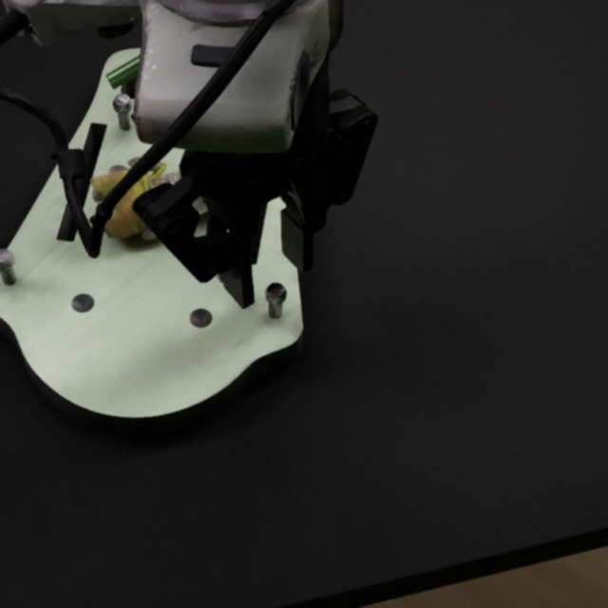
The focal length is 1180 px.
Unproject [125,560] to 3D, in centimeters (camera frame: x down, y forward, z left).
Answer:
(13.7, 63.1, 9.5)

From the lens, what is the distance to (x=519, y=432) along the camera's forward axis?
68.2 centimetres

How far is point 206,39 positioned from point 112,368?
0.248 m

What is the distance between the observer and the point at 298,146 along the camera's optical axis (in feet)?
1.823

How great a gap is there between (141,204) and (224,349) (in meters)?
0.127

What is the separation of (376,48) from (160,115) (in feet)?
1.327

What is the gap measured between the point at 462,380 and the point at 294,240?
0.433 ft

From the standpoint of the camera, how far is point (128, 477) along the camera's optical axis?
2.156 feet

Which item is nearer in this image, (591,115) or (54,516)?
(54,516)

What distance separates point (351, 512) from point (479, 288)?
0.172 metres

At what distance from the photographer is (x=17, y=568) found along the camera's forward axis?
626mm

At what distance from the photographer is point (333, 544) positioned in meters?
0.640

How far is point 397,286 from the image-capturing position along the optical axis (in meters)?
0.734

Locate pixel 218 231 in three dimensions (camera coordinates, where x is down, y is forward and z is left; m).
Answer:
(-0.039, 0.636, 0.046)

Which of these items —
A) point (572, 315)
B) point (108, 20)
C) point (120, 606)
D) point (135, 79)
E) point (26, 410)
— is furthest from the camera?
point (135, 79)

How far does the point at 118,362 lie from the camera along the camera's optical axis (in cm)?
67.2

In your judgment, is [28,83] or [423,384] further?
[28,83]

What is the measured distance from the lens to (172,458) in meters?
0.664

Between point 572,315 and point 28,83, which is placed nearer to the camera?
point 572,315

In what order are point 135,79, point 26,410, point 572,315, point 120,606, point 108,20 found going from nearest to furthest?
point 108,20 → point 120,606 → point 26,410 → point 572,315 → point 135,79

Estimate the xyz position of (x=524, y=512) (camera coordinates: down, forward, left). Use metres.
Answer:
(0.115, 0.655, -0.122)

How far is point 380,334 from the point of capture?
2.343 feet
